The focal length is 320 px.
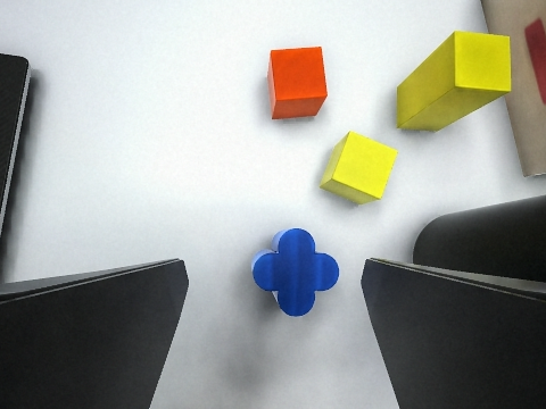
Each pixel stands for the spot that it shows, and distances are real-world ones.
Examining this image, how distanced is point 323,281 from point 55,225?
15.7 cm

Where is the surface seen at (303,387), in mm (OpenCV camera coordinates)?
(18, 110, 193)

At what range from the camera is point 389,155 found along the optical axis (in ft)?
0.58

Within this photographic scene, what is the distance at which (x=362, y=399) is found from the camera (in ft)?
0.64

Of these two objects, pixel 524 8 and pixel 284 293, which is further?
pixel 524 8

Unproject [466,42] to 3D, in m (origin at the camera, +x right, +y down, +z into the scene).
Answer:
(0.093, -0.078, 0.154)

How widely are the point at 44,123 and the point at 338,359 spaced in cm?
22.7

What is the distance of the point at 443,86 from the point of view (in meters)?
0.16

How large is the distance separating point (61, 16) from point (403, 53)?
8.63 inches

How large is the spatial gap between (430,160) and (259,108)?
117 millimetres

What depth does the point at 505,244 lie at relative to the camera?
124 millimetres

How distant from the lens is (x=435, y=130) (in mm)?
211

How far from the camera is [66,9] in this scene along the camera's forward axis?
20.2cm

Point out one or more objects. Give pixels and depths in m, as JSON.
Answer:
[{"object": "yellow upright block", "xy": [455, 68], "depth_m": 0.153}, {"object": "yellow cube", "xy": [357, 158], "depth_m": 0.177}, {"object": "blue clover shaped block", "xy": [298, 261], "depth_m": 0.158}, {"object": "red cube", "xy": [290, 98], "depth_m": 0.177}]

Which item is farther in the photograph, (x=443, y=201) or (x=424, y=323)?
(x=443, y=201)

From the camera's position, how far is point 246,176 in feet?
0.66

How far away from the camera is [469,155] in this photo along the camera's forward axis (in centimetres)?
21.5

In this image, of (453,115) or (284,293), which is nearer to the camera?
(284,293)
